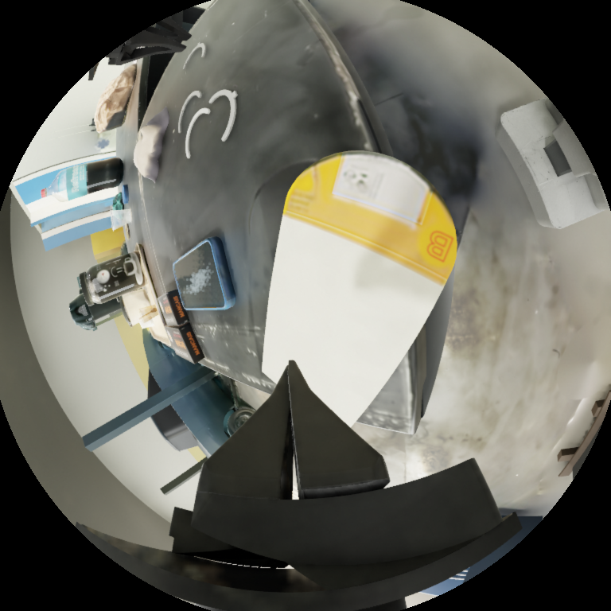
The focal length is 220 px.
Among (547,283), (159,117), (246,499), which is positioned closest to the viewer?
(246,499)

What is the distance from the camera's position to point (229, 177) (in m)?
0.174

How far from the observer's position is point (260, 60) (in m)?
0.101

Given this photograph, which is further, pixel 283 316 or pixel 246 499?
pixel 283 316

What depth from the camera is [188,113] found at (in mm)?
179

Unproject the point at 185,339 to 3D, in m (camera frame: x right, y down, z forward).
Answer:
(-0.213, 0.060, 0.349)

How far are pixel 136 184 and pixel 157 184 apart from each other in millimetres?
205

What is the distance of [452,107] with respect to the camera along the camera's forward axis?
602mm

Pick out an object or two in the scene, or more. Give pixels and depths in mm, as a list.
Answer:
- white cloth (149, 157): 240 mm
- phone (199, 291): 257 mm
- black printed jar (118, 274): 405 mm
- large cola bottle (106, 170): 408 mm

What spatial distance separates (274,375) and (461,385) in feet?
4.734

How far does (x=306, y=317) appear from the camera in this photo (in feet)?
0.550

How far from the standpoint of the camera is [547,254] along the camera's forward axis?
58.3cm

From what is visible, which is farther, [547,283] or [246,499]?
[547,283]

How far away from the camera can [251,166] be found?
0.154m

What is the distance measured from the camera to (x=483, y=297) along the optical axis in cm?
90.0

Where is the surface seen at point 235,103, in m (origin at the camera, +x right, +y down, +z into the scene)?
(-0.064, -0.184, 0.134)

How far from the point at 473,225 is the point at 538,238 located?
14.71 inches

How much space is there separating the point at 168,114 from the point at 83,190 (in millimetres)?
533
